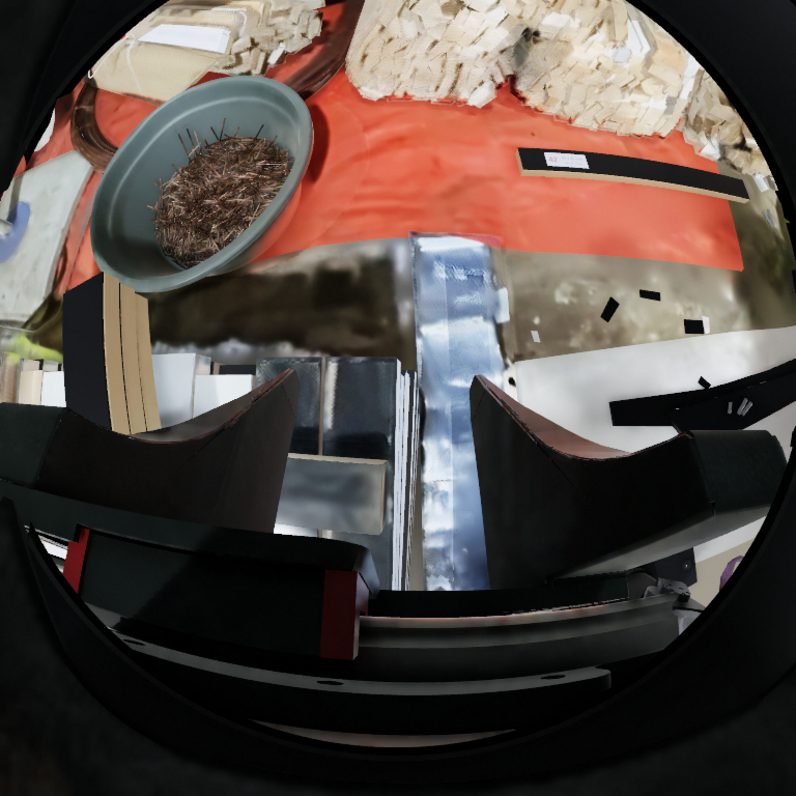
Operator: Which is closer to the manipulator's fingertips, the point at (432, 394) or the black wooden slat at (93, 381)?
Robot: The black wooden slat at (93, 381)
Operator: Tell me how much farther the gripper must advance to line up with the point at (202, 399). (Unit: cm)
Robot: About 4.0 cm
Operator: In a straight line, how far is the point at (178, 278) from the fingertips? (Unit: cm)
Robot: About 32.7 cm
Operator: My fingers vs the point at (202, 399): how far apart, left to right? (Unit: cm)
Robot: 12.6 cm left
